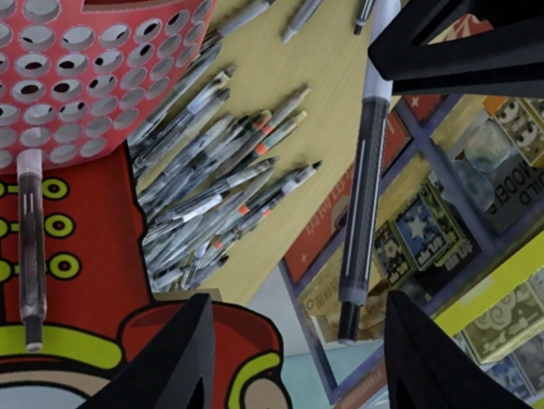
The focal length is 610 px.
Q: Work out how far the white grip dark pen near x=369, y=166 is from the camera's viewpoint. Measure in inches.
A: 8.3
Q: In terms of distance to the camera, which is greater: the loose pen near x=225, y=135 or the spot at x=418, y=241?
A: spot at x=418, y=241
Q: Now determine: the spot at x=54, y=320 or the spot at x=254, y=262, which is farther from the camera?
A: spot at x=254, y=262
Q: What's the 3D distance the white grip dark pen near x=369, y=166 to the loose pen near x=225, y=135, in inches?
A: 15.6
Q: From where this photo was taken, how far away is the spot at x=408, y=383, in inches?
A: 3.7
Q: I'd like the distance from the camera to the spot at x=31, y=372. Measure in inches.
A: 10.1
